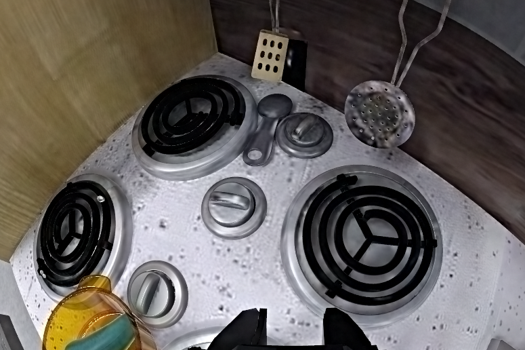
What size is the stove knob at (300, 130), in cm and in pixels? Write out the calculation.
Actual size ≈ 3.6 cm
Edge pixels: (285, 130), (324, 130)
Size in the image = 324 − 285 = 39 px
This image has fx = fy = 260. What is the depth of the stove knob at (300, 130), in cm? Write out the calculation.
Distance from the camera = focal length × actual size / size in the image = 260 × 3.6 / 39 = 24.0 cm
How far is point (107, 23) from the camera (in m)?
0.15
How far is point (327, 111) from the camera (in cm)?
25.7
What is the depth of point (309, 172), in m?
0.22
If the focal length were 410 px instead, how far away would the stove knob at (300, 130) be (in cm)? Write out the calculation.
Distance from the camera = focal length × actual size / size in the image = 410 × 3.6 / 39 = 37.8 cm
